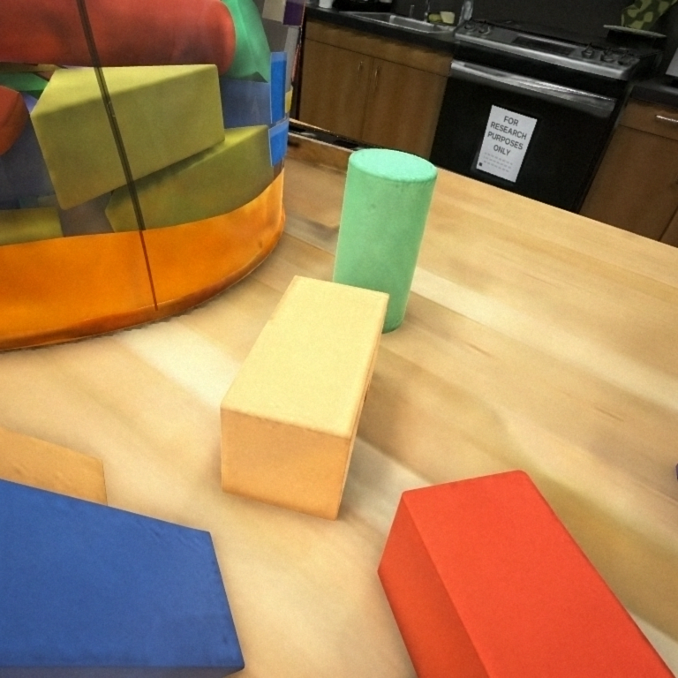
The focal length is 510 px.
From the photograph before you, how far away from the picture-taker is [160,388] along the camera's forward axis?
19.6 cm

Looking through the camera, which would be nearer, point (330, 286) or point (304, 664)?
point (304, 664)

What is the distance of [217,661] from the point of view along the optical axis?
0.118m

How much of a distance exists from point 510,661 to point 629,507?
10.4 centimetres

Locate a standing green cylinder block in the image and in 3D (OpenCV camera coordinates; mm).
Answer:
[374, 196], at (14, -56, 201)

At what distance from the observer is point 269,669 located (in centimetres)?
12.4

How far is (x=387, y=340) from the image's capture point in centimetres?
23.8

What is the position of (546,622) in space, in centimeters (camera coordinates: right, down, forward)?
(4.2, 5.7, 10.4)

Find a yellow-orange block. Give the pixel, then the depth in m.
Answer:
(279, 419), 0.139 m

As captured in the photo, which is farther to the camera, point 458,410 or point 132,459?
point 458,410

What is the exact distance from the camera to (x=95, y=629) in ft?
0.327

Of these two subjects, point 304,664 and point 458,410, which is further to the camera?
point 458,410

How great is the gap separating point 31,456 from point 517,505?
0.434 ft

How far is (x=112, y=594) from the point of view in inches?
4.27

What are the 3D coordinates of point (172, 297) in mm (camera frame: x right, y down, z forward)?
(-74, -18, 228)

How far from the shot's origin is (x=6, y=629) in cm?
8.7

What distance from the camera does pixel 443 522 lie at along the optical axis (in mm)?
120

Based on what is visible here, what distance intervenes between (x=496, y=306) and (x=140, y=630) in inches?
8.75

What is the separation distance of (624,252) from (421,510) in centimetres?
30.7
